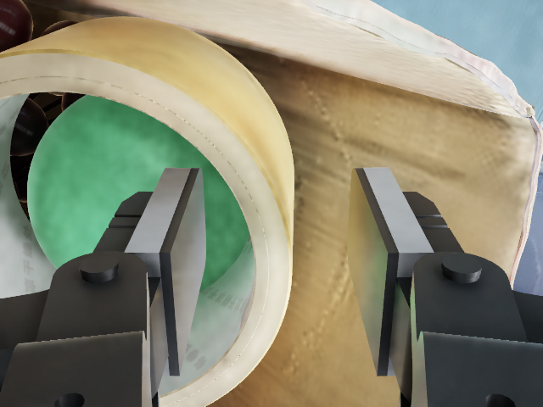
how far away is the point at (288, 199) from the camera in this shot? Looks like 138 mm.
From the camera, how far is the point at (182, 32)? 155 mm, roughly.
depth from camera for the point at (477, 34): It's roughly 360 mm from the lens.
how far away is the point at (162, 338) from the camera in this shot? That's 91 mm.
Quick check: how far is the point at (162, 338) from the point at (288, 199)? Around 55 mm, point to point.
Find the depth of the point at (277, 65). 196 mm, roughly.
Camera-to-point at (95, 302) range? It's roughly 75 mm from the lens.
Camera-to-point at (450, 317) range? 72 mm or so.
